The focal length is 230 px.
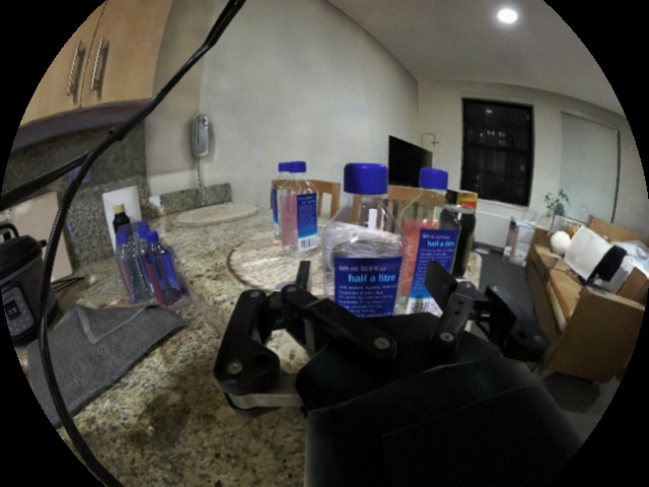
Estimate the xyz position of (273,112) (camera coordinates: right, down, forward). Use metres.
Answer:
(-0.325, -0.832, 1.239)

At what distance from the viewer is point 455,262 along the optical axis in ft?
1.081

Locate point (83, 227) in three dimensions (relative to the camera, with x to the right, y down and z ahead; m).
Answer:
(-1.040, -0.068, 0.571)

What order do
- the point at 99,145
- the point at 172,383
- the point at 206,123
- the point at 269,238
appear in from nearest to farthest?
1. the point at 99,145
2. the point at 172,383
3. the point at 269,238
4. the point at 206,123

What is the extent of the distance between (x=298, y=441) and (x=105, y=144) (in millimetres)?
328

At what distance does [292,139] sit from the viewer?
1420 millimetres

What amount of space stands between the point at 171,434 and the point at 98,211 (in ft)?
3.217

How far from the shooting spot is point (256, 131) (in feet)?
3.908

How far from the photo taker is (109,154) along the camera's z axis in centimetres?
59.9

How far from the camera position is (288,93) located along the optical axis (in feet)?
4.196

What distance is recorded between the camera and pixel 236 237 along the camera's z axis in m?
0.561

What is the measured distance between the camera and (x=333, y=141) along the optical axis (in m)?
1.741

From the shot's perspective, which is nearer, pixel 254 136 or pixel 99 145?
pixel 99 145

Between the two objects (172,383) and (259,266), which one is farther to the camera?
(259,266)

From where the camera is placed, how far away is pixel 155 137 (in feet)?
2.512

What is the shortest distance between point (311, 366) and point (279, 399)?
0.056 feet

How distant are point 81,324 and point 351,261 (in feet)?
2.025
